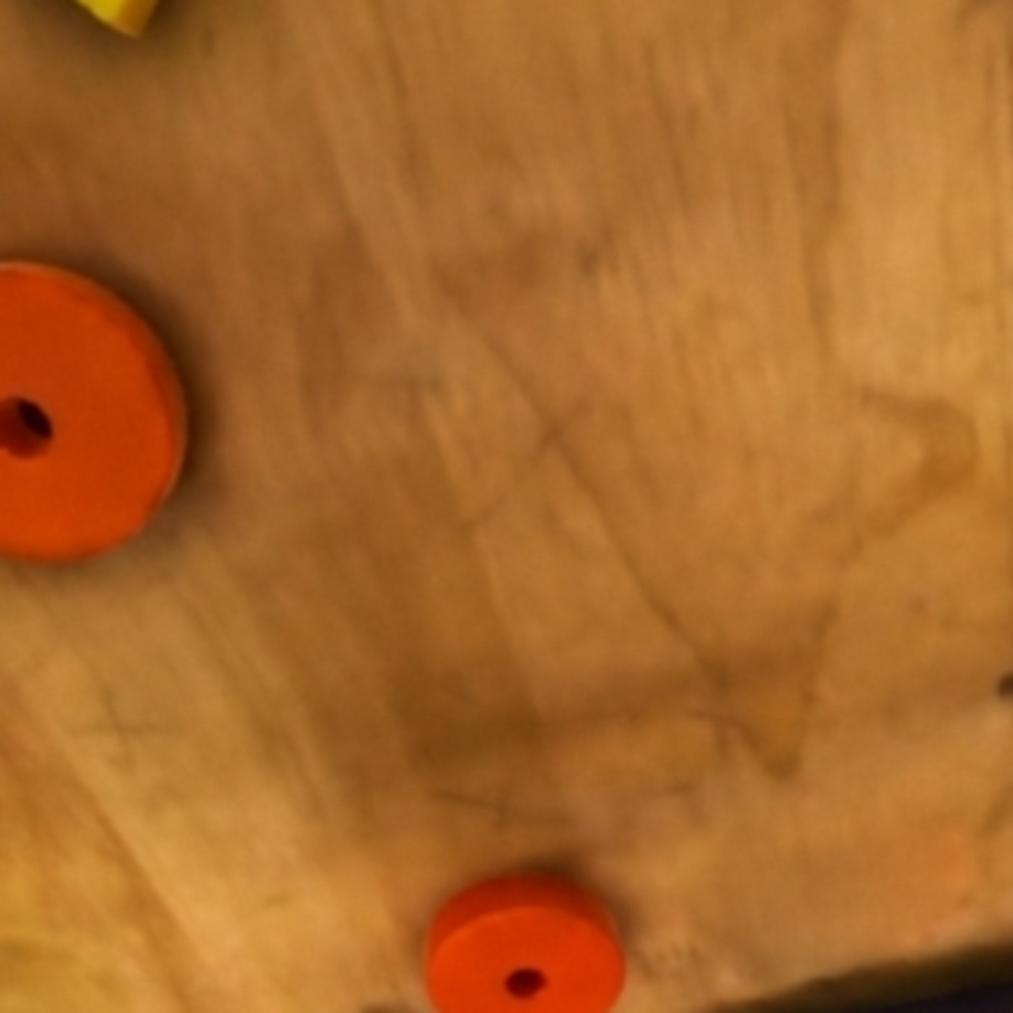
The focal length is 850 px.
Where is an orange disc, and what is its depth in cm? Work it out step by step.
Pixel: (502, 981)
Edges: (424, 959), (624, 959)
Apparent size = 624 − 424 = 200 px
Physical size ≈ 3.5 cm
Depth = focal length × physical size / apparent size = 850 × 3.5 / 200 = 14.9 cm
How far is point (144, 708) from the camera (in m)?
0.14
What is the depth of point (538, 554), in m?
0.12
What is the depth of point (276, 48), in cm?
9.7
